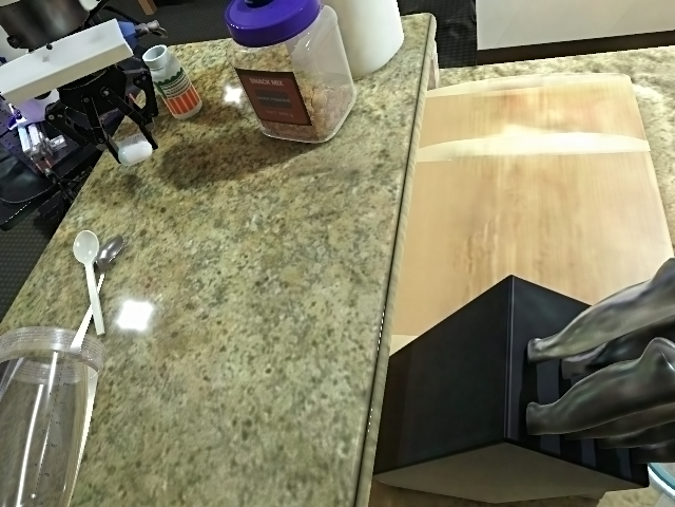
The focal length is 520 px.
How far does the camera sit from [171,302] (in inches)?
23.90

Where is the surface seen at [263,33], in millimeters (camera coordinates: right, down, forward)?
(-83, -247, 583)

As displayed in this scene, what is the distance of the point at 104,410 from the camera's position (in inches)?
21.42

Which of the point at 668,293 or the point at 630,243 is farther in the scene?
the point at 630,243

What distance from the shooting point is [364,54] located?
740 mm

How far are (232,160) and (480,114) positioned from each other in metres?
0.378

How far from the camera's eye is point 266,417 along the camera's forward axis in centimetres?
49.5

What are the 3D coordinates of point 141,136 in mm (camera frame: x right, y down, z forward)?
(-265, -158, 702)

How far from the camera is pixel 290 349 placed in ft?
1.745

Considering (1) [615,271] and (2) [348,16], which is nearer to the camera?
(1) [615,271]

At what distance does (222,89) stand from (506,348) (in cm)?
65.5

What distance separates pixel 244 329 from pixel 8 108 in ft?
3.792

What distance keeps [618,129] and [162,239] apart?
2.061 ft

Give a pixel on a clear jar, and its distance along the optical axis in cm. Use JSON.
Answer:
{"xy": [311, 91], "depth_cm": 63.4}

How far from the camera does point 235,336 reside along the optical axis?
1.829 ft

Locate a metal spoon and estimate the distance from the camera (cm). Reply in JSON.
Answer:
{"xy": [107, 251], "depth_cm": 66.2}

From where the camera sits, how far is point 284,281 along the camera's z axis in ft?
1.917

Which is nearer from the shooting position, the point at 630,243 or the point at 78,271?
the point at 630,243

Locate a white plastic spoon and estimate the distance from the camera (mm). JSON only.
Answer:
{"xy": [84, 246], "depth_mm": 694}

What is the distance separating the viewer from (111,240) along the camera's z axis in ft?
2.244

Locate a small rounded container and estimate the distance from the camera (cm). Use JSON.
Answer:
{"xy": [138, 148], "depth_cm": 68.0}
